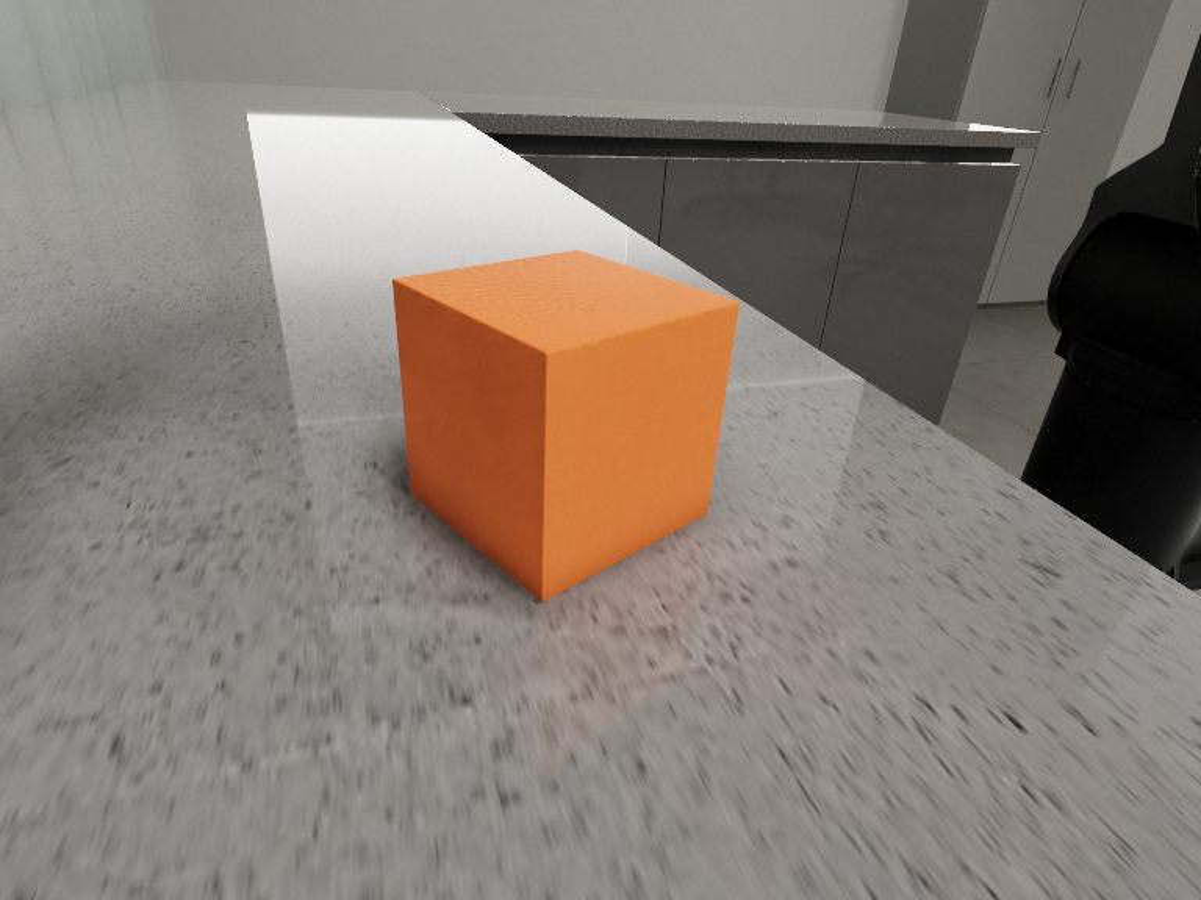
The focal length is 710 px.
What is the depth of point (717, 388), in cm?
17.5
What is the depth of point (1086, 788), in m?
0.126
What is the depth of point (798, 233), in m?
1.755
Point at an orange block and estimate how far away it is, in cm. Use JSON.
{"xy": [554, 425], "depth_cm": 14.1}
